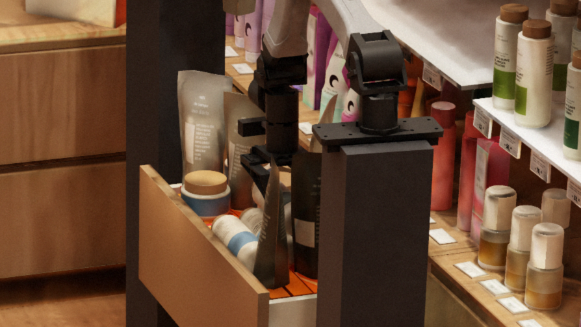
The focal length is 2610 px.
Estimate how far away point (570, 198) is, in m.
3.984
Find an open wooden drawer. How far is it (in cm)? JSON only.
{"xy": [209, 280], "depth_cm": 452.1}
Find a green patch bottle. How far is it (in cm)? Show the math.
Position in the image: (528, 113)
Endpoints: (531, 127), (537, 18)
Apparent size = √((537 - 531)² + (127 - 18)²) = 109 px
Physical size ≈ 17.3 cm
Distance from the camera = focal length × physical size / apparent size = 2610 × 17.3 / 109 = 414.2 cm
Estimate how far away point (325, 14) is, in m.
4.158
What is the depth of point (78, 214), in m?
5.527
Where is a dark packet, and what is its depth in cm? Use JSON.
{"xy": [275, 256], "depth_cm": 436.9}
